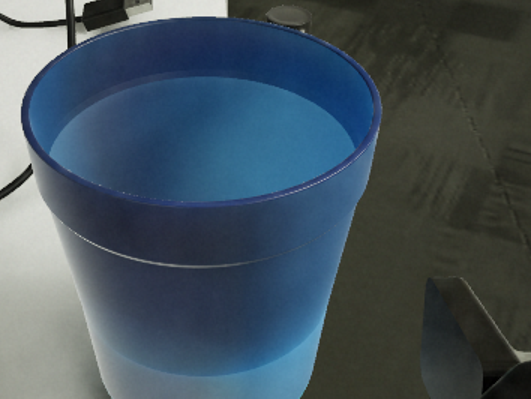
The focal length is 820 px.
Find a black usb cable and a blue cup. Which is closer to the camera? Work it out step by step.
Black usb cable: at (93, 20), depth ~ 37.0 cm
Blue cup: at (171, 249), depth ~ 15.2 cm
Depths: 15.2 < 37.0
Answer: blue cup
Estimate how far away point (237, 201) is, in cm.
14.5
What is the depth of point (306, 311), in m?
0.18
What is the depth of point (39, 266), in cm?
25.4
